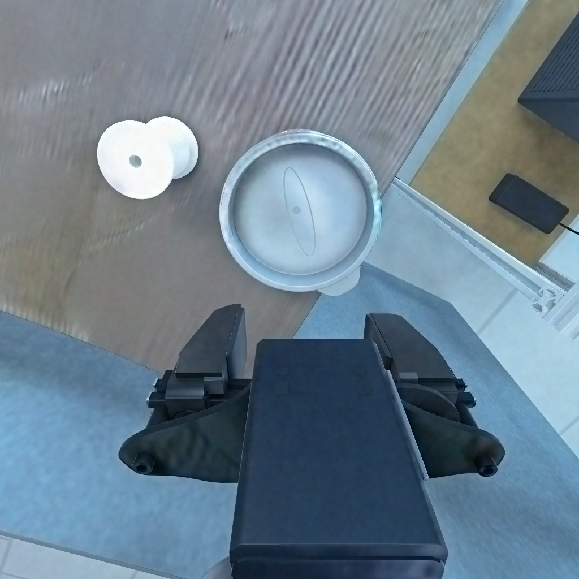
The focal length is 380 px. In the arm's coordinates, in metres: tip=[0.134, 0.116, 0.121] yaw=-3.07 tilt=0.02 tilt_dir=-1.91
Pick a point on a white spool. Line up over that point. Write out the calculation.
White spool: at (130, 170)
Where the gripper would land: (299, 264)
Gap right in the picture ≈ -0.071 m
Gap up in the picture ≈ 0.062 m
Picture right, in the arm's axes = (cos(yaw), sin(yaw)) = (cos(-3.07), sin(-3.07)) = (-0.997, -0.072)
Picture up, in the arm's axes = (-sin(yaw), cos(yaw)) = (0.072, -0.997)
Move = gap right × picture right + gap up × picture up = -0.071 × (-0.997, -0.072) + 0.062 × (0.072, -0.997) = (0.075, -0.057) m
Target = tip + move = (0.134, 0.116) + (0.075, -0.057) = (0.209, 0.059) m
Distance to move = √(0.075² + (-0.057)²) = 0.094 m
Already lined up (within 0.02 m)? 0.094 ≥ 0.02, so no
